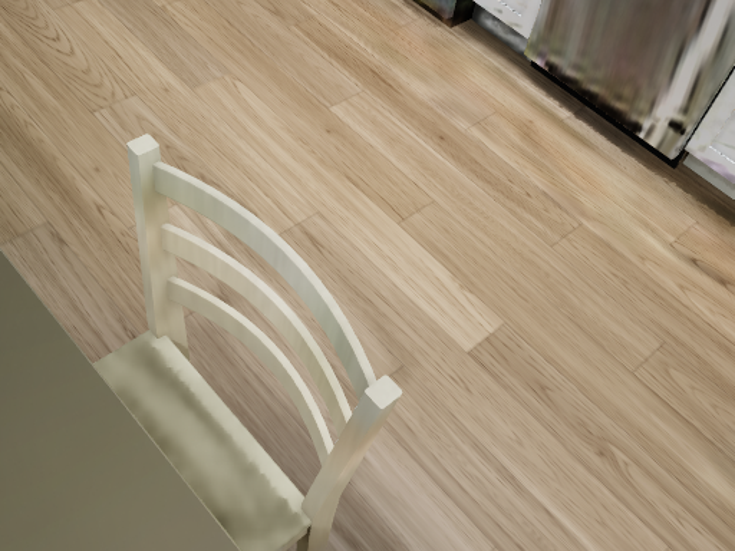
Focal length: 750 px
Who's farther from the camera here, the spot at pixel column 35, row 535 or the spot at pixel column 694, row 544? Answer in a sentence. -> The spot at pixel column 694, row 544 lies farther out.
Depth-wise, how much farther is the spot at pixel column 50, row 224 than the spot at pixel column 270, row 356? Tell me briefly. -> 0.98 m more distance.
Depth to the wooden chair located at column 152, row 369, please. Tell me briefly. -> Around 1.08 m.
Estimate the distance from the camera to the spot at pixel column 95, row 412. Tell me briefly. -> 0.72 m, roughly.
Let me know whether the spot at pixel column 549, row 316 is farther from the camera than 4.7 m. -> no
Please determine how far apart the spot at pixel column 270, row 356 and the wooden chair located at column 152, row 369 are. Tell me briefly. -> About 0.20 m apart.
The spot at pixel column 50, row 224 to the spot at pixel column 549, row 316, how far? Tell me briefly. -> Approximately 1.35 m.
